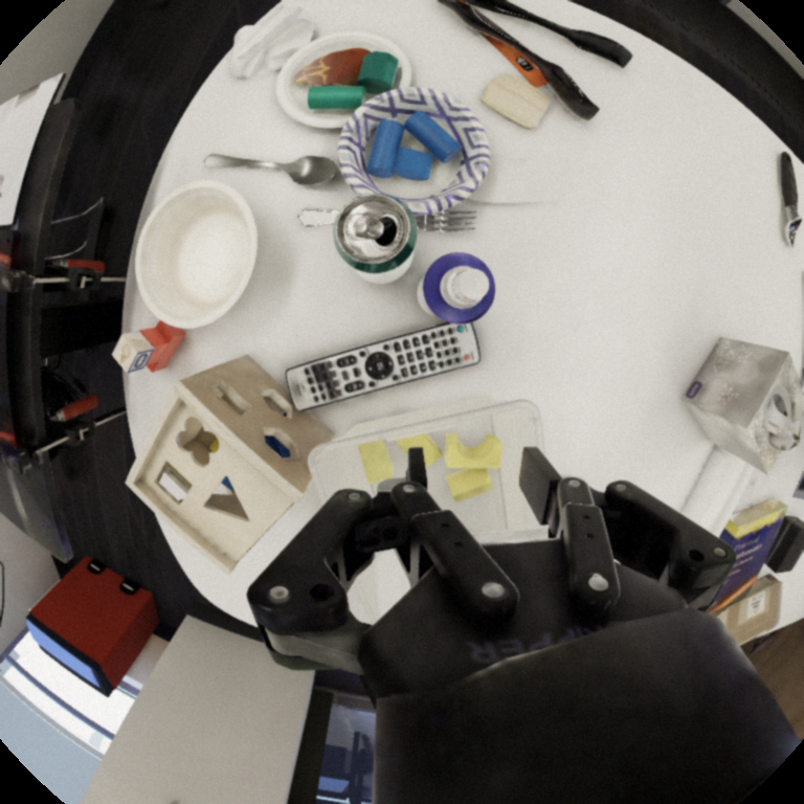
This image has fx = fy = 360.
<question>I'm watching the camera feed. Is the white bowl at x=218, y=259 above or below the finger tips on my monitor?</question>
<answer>In the shot, the white bowl at x=218, y=259 is above the finger tips.</answer>
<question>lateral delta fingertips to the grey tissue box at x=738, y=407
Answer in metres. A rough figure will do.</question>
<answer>For the grey tissue box at x=738, y=407: 0.36 metres right.</answer>
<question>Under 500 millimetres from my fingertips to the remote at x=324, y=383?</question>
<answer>yes</answer>
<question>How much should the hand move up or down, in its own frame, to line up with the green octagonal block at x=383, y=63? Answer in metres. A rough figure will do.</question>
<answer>In the gripper's own frame, the vertical correction needed to align with the green octagonal block at x=383, y=63 is 0.34 metres up.</answer>
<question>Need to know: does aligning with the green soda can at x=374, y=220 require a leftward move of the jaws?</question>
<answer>yes</answer>
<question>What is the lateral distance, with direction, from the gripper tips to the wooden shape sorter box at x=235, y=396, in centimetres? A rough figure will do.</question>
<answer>Close to 19 centimetres left.</answer>
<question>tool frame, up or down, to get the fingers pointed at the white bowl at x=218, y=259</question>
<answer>To aim directly at the white bowl at x=218, y=259, the end effector must shift, in its own frame, up.</answer>
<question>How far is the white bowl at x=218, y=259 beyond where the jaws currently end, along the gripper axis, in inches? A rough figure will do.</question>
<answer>Around 9 inches forward.</answer>
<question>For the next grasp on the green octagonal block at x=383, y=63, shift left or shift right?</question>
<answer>It's left for the green octagonal block at x=383, y=63.</answer>
